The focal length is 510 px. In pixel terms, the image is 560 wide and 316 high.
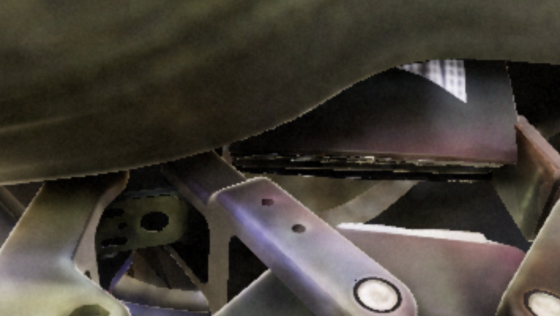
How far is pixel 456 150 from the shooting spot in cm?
14.3

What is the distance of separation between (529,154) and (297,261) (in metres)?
0.090

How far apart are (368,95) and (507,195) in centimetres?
5.0

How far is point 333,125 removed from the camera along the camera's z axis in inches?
5.75

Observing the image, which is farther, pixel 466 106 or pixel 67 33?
pixel 466 106

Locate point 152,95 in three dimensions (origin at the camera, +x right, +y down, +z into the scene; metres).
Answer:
(-0.020, -0.010, 0.082)

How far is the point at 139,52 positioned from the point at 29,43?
0.015m

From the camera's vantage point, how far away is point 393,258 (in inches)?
3.57

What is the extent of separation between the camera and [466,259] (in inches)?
3.61

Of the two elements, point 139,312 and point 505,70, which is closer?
point 139,312

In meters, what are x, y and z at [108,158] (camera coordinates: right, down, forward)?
(-0.030, 0.000, 0.090)

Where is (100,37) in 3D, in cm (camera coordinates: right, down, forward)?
(-2.6, -1.7, 7.4)

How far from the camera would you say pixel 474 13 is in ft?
0.400

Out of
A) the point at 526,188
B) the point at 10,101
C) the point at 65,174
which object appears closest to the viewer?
the point at 10,101

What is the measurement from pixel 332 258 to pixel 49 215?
1.97 inches

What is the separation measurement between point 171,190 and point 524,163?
0.096m

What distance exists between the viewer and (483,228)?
7.95 inches

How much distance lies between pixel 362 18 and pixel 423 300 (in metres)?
0.062

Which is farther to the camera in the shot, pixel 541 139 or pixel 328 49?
pixel 541 139

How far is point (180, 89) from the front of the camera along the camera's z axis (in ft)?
0.277

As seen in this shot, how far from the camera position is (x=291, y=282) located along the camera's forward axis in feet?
0.261

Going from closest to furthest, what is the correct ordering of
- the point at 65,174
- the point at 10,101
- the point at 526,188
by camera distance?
the point at 10,101, the point at 65,174, the point at 526,188

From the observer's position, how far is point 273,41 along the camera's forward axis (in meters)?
0.096
